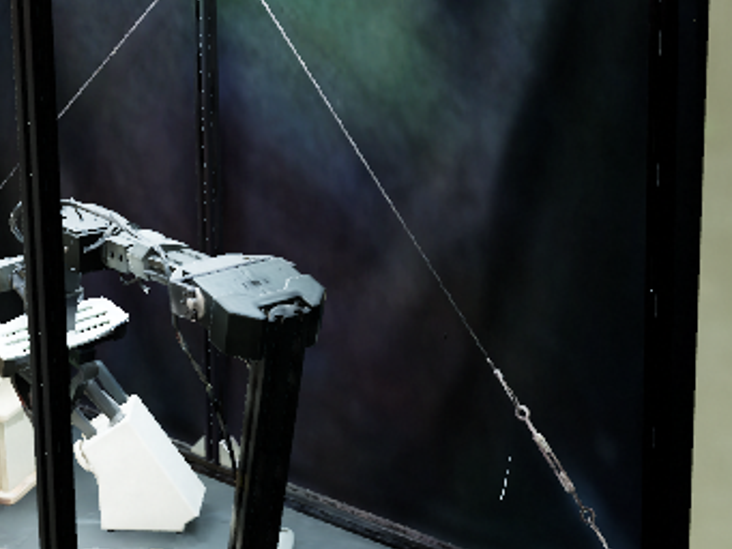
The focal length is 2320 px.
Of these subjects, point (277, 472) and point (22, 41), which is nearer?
point (22, 41)

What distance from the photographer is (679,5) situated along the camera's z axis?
2106mm

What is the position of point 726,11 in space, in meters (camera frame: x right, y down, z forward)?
(0.460, -0.336, 2.974)

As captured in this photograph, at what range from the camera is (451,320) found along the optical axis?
239.5 centimetres

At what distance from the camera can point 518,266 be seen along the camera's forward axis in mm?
2316

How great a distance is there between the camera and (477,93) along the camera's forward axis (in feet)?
7.519

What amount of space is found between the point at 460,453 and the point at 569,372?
188 millimetres

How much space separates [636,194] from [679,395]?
198 millimetres

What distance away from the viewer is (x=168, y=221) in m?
2.650

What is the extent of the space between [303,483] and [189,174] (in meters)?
0.370

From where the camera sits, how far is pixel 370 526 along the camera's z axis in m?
2.521

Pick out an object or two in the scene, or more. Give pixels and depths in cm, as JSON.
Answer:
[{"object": "white knife block", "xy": [153, 468], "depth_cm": 251.1}]

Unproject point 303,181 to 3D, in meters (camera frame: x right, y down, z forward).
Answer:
(-0.067, -0.100, 2.486)

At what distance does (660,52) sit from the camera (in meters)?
2.099

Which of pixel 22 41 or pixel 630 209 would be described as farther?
pixel 630 209

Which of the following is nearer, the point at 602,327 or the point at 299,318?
the point at 299,318

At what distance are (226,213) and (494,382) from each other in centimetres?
39.4

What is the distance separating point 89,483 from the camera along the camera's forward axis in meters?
2.665
